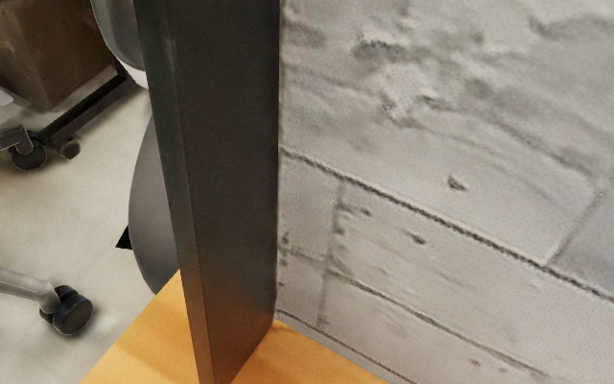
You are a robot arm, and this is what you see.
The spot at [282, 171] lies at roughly 199mm from the camera.
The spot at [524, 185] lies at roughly 148mm from the camera.
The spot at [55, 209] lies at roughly 1042mm from the camera.
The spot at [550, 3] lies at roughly 115mm from the camera.
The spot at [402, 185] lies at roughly 172mm from the camera.
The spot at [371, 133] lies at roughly 165mm from the camera.
